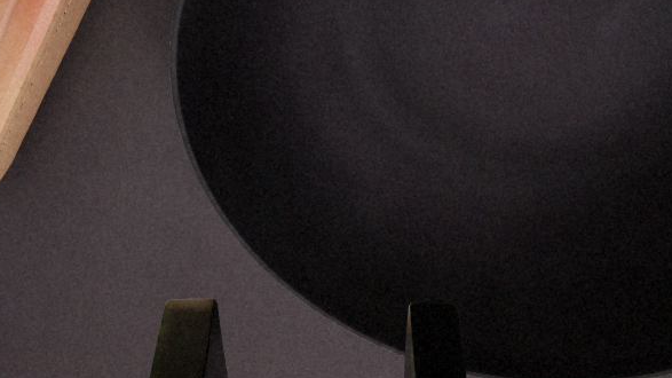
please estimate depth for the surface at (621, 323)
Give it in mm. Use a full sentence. Along the camera's viewing axis, the surface at (621, 323) is 255 mm out.
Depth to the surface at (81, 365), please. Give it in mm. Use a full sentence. The camera sees the surface at (81, 365) at a depth of 459 mm.
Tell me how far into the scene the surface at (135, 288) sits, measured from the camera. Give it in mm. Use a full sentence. Relative to the camera, the surface at (135, 288) sits at a depth of 402 mm.
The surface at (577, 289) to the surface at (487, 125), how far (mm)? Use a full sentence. From the surface at (577, 289) to the surface at (487, 125) it is 58 mm.
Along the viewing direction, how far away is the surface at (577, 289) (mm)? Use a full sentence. The z-distance from the camera to the surface at (577, 289) is 267 mm.
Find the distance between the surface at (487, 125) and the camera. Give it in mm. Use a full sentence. In camera coordinates, the surface at (487, 125) has a depth of 276 mm.
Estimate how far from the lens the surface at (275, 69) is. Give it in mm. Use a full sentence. The estimated depth of the surface at (275, 69) from the camera is 254 mm.
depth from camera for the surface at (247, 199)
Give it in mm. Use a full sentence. The camera depth at the surface at (247, 199) is 252 mm.
